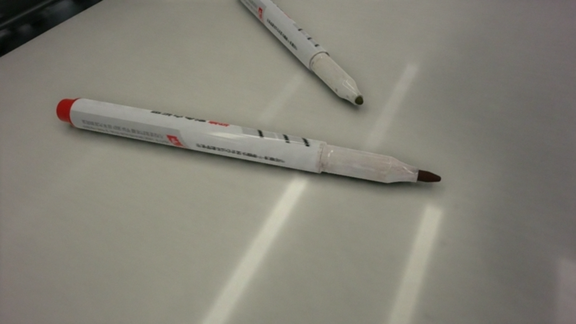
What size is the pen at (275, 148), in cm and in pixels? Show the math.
True size ≈ 13.3 cm
Opposite edges: (56, 108), (440, 179)
Size in pixels = √((440 - 56)² + (179 - 108)²) = 391 px
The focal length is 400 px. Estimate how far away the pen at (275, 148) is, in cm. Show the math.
Distance = focal length × true size / size in pixels = 400 × 13.3 / 391 = 13.6 cm
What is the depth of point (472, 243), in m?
0.11
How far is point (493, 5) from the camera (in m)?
0.20
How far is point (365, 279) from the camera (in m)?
0.10
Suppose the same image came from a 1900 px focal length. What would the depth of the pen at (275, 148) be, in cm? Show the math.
Distance = focal length × true size / size in pixels = 1900 × 13.3 / 391 = 64.6 cm
